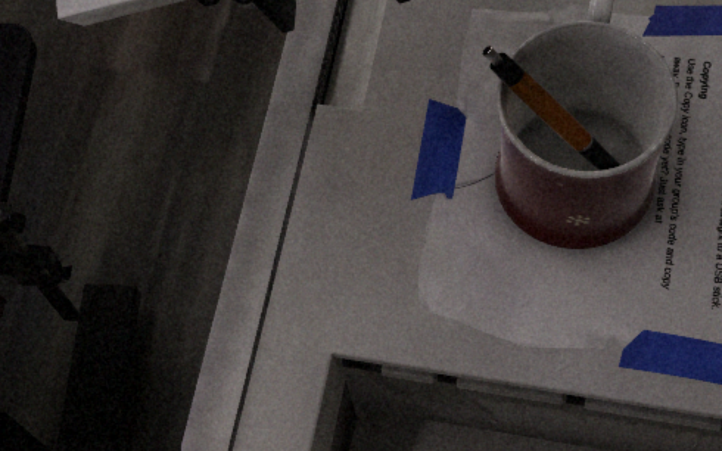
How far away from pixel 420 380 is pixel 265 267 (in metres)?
0.11

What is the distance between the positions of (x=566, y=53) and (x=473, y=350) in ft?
0.55

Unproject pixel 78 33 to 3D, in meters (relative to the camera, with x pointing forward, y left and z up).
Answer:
(2.017, 0.432, 0.295)

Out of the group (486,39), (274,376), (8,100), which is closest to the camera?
(274,376)

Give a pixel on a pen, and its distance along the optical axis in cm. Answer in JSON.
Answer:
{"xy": [601, 161], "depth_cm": 71.4}

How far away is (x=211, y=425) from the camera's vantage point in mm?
718

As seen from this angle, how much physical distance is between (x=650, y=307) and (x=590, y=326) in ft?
0.12

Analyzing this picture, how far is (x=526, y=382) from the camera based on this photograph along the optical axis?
0.71 meters

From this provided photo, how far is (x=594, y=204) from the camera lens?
69.2 centimetres

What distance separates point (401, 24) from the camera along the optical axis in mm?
812

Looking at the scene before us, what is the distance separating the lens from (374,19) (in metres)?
0.83

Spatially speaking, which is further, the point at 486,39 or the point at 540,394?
the point at 486,39

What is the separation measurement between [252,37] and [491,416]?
4.216ft

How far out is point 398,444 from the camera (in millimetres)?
795

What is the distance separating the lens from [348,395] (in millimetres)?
809

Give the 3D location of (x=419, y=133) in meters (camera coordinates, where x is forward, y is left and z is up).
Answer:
(0.779, -0.034, 0.054)

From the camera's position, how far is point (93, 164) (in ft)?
6.30

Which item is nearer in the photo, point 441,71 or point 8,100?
point 441,71
